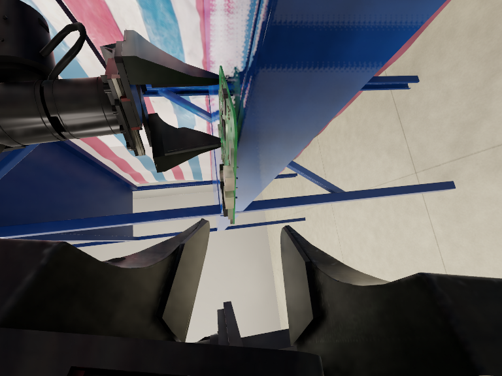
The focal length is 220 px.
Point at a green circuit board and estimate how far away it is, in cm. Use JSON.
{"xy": [225, 101], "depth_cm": 15.6}
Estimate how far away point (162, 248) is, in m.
0.090
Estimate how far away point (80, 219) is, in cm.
52.0
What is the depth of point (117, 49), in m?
0.179
